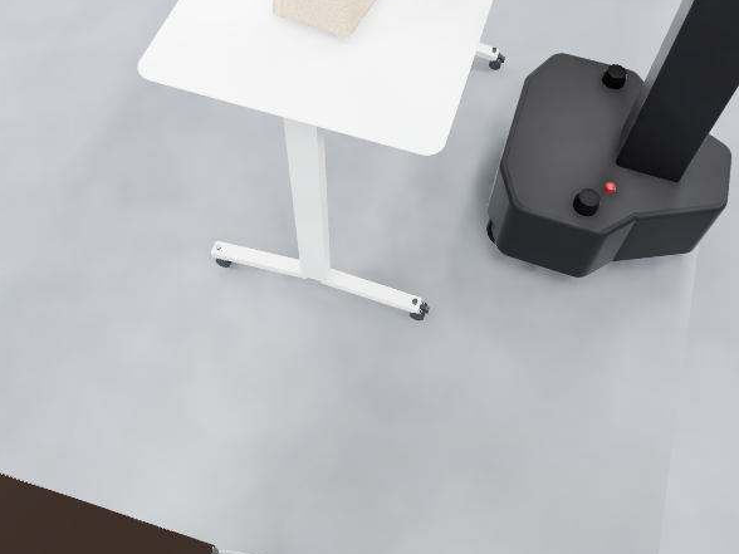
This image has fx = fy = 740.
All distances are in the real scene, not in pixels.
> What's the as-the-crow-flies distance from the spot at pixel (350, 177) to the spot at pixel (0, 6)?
roughly 1.35 meters
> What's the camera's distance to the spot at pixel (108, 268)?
roughly 2.14 meters
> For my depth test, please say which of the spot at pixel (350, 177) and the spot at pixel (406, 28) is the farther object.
the spot at pixel (350, 177)
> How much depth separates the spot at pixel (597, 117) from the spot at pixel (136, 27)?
roughly 0.57 meters
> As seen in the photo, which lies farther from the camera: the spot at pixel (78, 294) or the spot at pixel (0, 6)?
the spot at pixel (0, 6)
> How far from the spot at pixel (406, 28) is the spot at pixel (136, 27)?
roughly 1.43 meters
